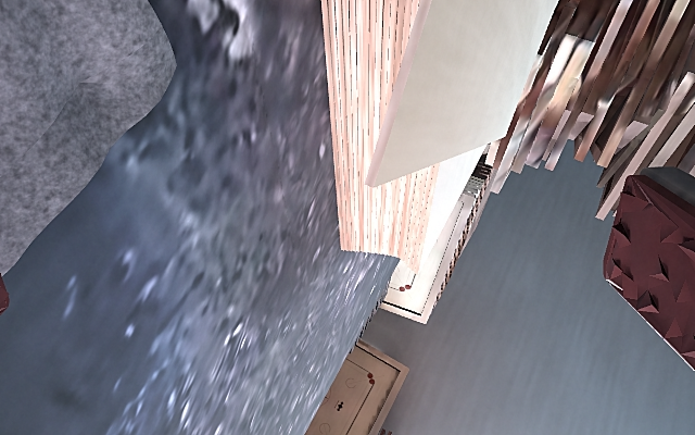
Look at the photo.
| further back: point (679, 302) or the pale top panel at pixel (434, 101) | the pale top panel at pixel (434, 101) |
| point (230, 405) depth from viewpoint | 40 centimetres |
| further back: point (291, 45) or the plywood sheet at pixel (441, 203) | the plywood sheet at pixel (441, 203) |
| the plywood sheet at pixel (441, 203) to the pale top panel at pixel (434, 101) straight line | 23 centimetres |
